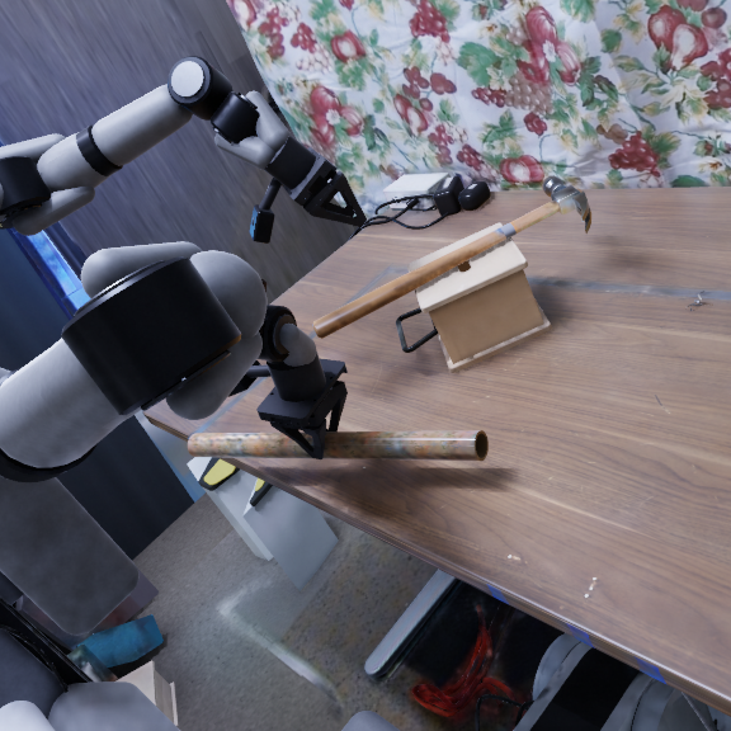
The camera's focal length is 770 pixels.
the wooden box at (x=495, y=279) real width (inches) = 5.3
the hammer at (x=387, y=292) / the black power adapter at (x=452, y=185) distance (inches) = 20.5
nearer to lens (the wooden box at (x=495, y=279) / the black power adapter at (x=452, y=185)) = wooden box
